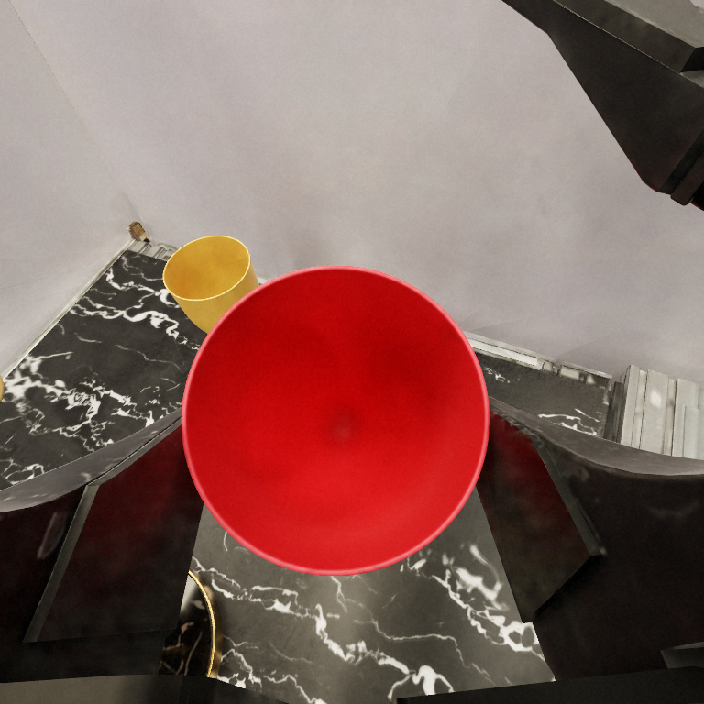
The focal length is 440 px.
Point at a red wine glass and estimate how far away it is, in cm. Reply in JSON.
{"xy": [392, 397], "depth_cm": 19.9}
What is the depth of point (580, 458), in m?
0.08
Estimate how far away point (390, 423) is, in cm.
20.2
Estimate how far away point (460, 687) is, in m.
0.36
